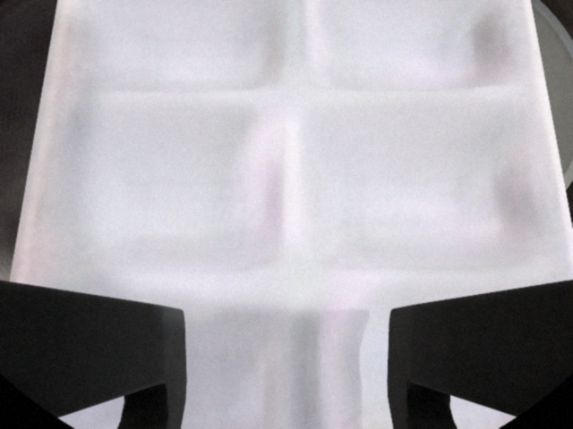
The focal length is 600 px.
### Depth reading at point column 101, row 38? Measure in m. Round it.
Its depth is about 0.12 metres.

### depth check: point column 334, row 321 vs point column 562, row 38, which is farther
I'd go with point column 562, row 38.

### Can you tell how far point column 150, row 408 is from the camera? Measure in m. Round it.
Estimated at 0.08 metres.

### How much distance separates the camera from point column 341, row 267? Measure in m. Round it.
That's 0.10 metres.

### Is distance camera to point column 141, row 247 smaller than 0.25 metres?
yes

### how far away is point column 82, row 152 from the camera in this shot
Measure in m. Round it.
About 0.11 metres.

